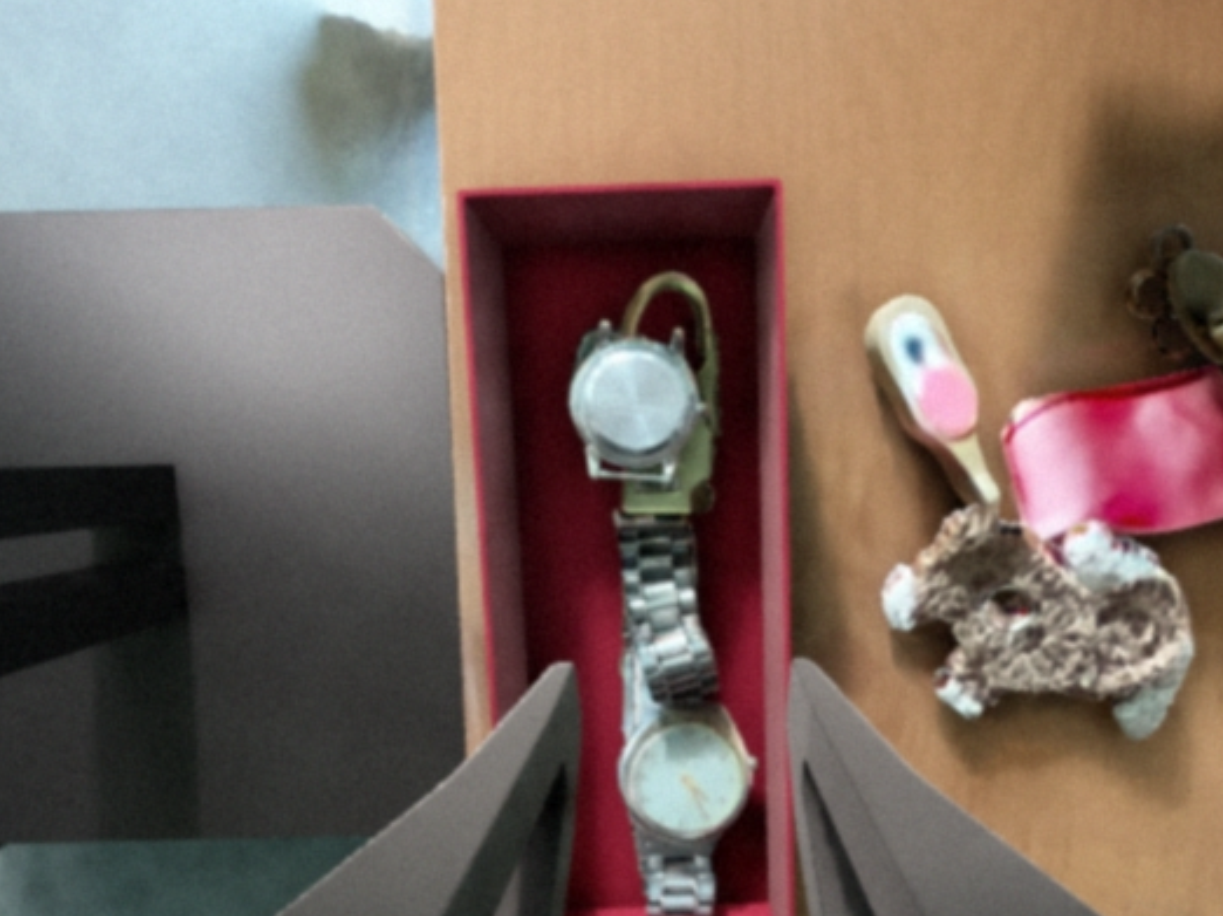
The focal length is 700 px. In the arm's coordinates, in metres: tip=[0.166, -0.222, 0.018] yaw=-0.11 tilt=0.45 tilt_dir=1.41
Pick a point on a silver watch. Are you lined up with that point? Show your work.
Silver watch: pixel (689, 771)
Where the gripper would land: (678, 613)
Gap right in the image ≈ 0.003 m
Gap up in the image ≈ -0.042 m
Image right, in the arm's axes = (cos(yaw), sin(yaw)) = (cos(-0.11), sin(-0.11)) = (0.994, -0.110)
Image up, in the arm's axes = (-sin(yaw), cos(yaw)) = (0.110, 0.994)
Move = gap right · image right + gap up · image up = 0.003 · (0.994, -0.110) + (-0.042) · (0.110, 0.994) = (-0.002, -0.042) m
Target = tip + move = (0.166, -0.222) + (-0.002, -0.042) = (0.164, -0.264) m
Distance to move = √((-0.002)² + (-0.042)²) = 0.042 m
Lined up (within 0.02 m)? 0.042 ≥ 0.02, so no
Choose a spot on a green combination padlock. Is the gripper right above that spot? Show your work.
Green combination padlock: pixel (687, 455)
Where the gripper would land: (678, 613)
Gap right in the image ≈ 0.003 m
Gap up in the image ≈ 0.037 m
Image right, in the arm's axes = (cos(yaw), sin(yaw)) = (cos(-0.11), sin(-0.11)) = (0.994, -0.110)
Image up, in the arm's axes = (-sin(yaw), cos(yaw)) = (0.110, 0.994)
Move = gap right · image right + gap up · image up = 0.003 · (0.994, -0.110) + 0.037 · (0.110, 0.994) = (0.007, 0.036) m
Target = tip + move = (0.166, -0.222) + (0.007, 0.036) = (0.173, -0.186) m
Distance to move = √(0.007² + 0.036²) = 0.037 m
Lined up (within 0.02 m)? 0.037 ≥ 0.02, so no
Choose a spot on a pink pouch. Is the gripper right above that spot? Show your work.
Pink pouch: pixel (1116, 455)
Where the gripper would land: (678, 613)
Gap right in the image ≈ 0.108 m
Gap up in the image ≈ 0.035 m
Image right, in the arm's axes = (cos(yaw), sin(yaw)) = (cos(-0.11), sin(-0.11)) = (0.994, -0.110)
Image up, in the arm's axes = (-sin(yaw), cos(yaw)) = (0.110, 0.994)
Move = gap right · image right + gap up · image up = 0.108 · (0.994, -0.110) + 0.035 · (0.110, 0.994) = (0.111, 0.023) m
Target = tip + move = (0.166, -0.222) + (0.111, 0.023) = (0.277, -0.199) m
Distance to move = √(0.111² + 0.023²) = 0.113 m
Lined up (within 0.02 m)? 0.113 ≥ 0.02, so no
